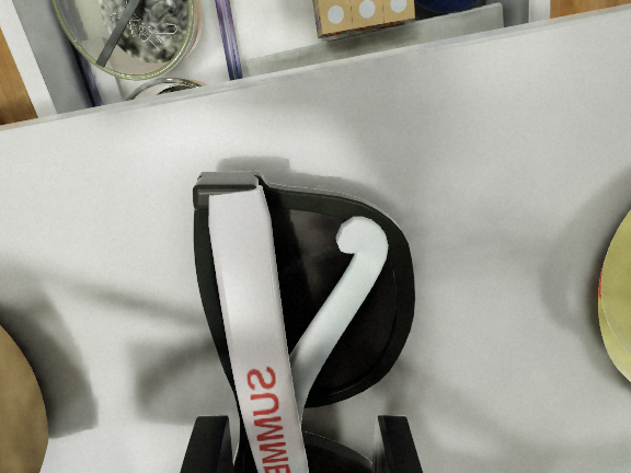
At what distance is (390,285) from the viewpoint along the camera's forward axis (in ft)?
0.323

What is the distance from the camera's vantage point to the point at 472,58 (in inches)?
3.39

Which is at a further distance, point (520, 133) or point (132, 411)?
point (132, 411)

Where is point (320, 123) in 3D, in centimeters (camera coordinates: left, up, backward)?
(-0.1, 2.4, -8.9)

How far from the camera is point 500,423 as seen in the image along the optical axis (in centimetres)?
12.5

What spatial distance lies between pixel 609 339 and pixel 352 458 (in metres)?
0.074

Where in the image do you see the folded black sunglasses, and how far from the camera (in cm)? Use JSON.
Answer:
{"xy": [290, 284], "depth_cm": 9.7}

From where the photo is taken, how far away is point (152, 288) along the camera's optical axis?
10.3 cm

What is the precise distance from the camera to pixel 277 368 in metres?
0.079

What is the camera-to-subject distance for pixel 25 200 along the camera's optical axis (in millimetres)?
93

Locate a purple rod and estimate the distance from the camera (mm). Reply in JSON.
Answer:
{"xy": [229, 45], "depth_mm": 298}

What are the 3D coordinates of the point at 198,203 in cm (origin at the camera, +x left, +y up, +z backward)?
(2.1, 0.6, -7.5)

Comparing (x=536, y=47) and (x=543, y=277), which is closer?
(x=536, y=47)

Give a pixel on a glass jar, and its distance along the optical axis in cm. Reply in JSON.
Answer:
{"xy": [77, 26], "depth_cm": 25.4}

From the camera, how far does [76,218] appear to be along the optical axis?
95 millimetres

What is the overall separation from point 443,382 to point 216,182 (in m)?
0.083

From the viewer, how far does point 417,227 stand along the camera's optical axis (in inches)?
3.92

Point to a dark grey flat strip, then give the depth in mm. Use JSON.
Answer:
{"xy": [103, 60], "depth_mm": 253}

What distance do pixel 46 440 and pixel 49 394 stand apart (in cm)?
1.1

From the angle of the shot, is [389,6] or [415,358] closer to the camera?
[415,358]

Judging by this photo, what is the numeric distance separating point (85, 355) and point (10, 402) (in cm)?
1.9
